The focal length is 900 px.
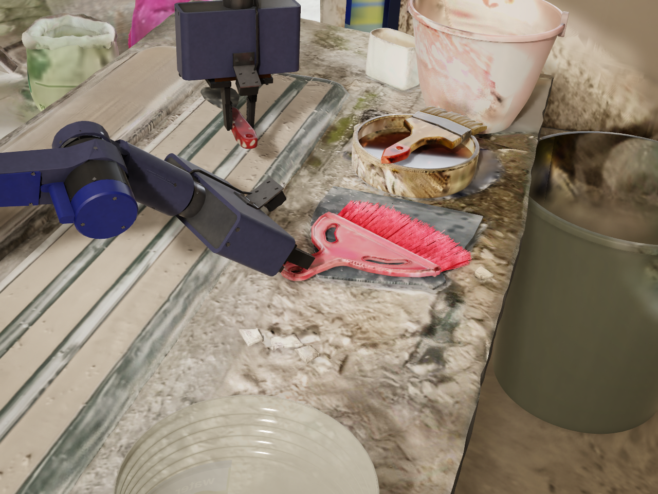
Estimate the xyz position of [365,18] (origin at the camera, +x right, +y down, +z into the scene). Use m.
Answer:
(0.086, -0.542, 2.146)

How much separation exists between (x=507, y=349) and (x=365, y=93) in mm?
685

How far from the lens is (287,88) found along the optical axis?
1471 mm

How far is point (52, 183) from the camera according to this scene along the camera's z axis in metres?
0.754

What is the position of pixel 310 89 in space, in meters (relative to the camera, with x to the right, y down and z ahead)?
(-0.031, -0.255, 1.471)

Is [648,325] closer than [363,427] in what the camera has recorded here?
No

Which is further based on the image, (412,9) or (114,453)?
(412,9)

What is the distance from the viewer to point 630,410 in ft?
6.013

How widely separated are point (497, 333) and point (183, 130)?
935 mm

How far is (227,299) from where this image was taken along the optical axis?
100.4 cm

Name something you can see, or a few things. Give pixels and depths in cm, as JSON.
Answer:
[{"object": "pink plastic hand brush", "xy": [352, 236], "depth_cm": 110.8}, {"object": "paint brush", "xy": [462, 127], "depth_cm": 129.2}]

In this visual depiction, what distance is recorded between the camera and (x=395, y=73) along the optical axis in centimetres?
152.4

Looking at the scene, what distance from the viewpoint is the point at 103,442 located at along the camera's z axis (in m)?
0.811

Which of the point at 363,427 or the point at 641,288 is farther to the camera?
the point at 641,288

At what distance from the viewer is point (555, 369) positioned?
5.905 feet

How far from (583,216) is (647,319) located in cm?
41.5

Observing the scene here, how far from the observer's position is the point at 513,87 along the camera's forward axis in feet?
4.408

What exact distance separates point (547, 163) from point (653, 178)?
233 mm
